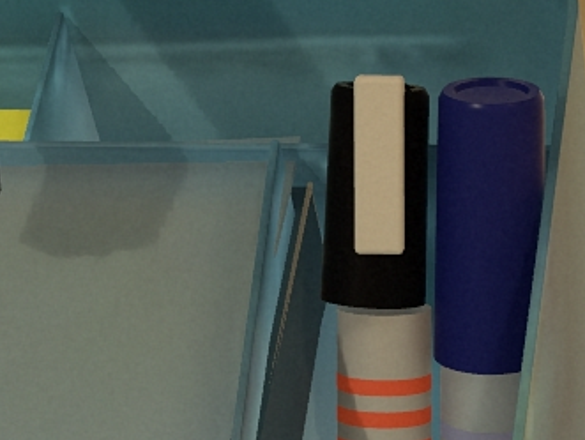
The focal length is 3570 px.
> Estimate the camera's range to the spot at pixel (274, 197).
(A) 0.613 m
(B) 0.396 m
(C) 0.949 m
(A) 0.613 m
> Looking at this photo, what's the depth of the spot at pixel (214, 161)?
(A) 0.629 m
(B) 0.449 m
(A) 0.629 m
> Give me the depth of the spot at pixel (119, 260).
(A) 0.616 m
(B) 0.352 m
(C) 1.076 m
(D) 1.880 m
(A) 0.616 m
